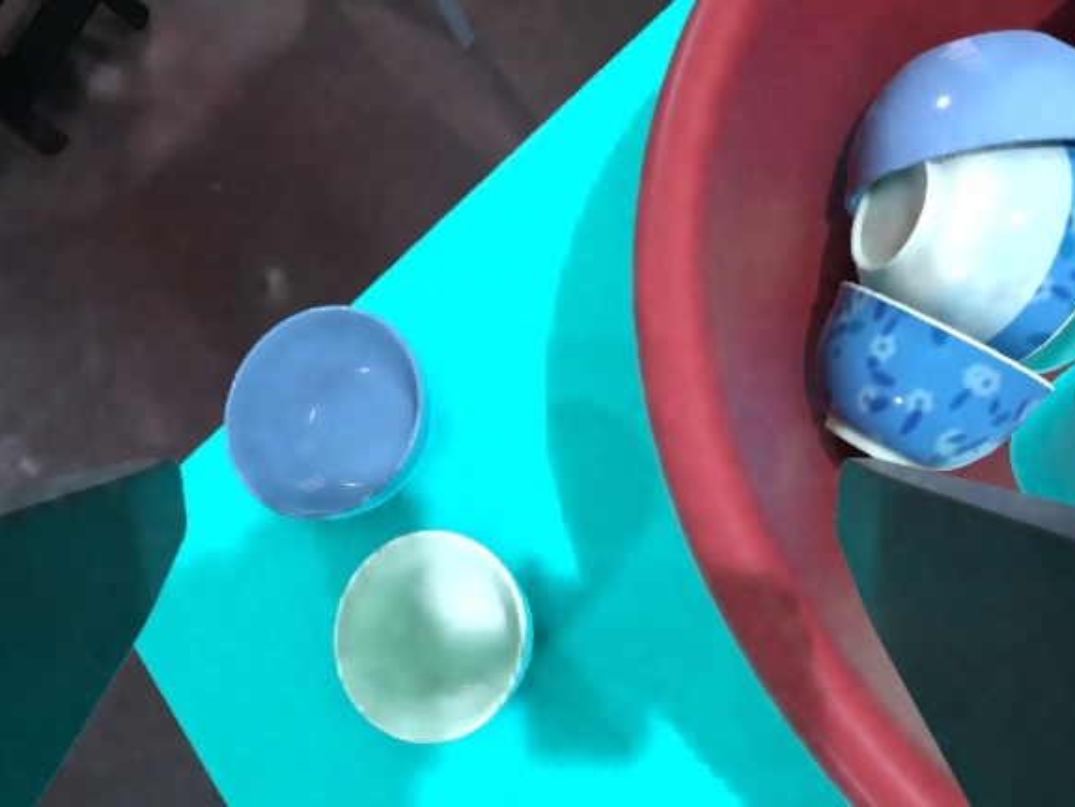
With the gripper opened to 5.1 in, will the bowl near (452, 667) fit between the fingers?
yep

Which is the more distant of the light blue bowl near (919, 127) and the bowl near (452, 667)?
bowl

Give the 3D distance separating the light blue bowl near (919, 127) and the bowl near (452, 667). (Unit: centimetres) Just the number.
27.8

